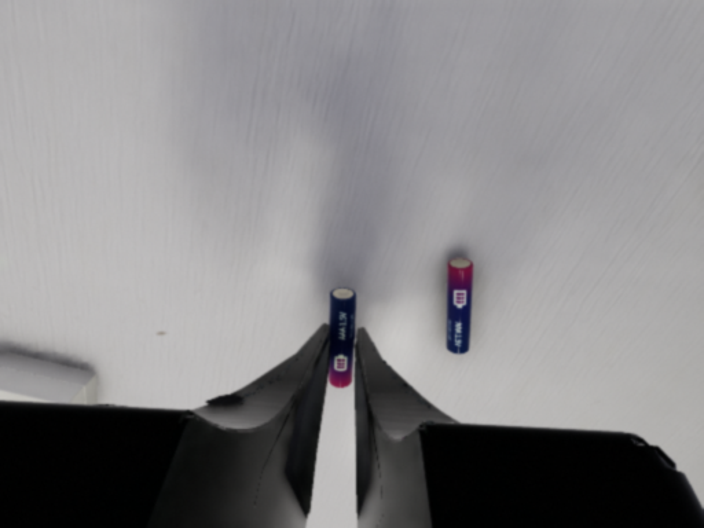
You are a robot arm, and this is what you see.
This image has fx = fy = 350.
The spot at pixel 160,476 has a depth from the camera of 0.026 m.
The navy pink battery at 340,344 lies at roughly 0.137 m from the camera.
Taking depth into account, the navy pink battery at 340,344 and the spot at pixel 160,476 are 0.112 m apart.
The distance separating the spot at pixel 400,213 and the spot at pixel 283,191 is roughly 0.046 m.
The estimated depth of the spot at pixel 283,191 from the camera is 0.137 m.
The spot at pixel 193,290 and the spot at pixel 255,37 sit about 0.104 m from each other.
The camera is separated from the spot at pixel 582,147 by 0.126 m.
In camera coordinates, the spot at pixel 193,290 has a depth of 0.159 m.
